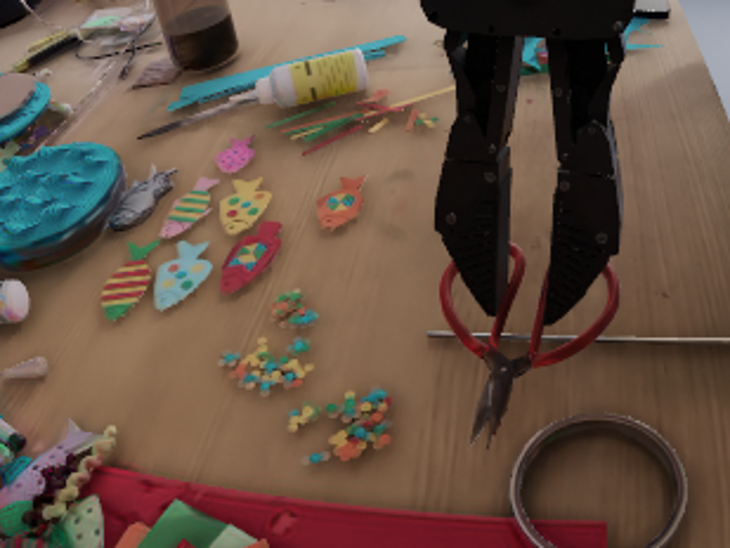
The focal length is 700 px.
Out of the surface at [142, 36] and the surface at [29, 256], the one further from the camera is the surface at [142, 36].
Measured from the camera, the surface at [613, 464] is 33 cm away.
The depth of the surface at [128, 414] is 40 cm.
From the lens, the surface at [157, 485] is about 35 cm away.
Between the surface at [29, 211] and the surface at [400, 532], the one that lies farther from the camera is the surface at [29, 211].
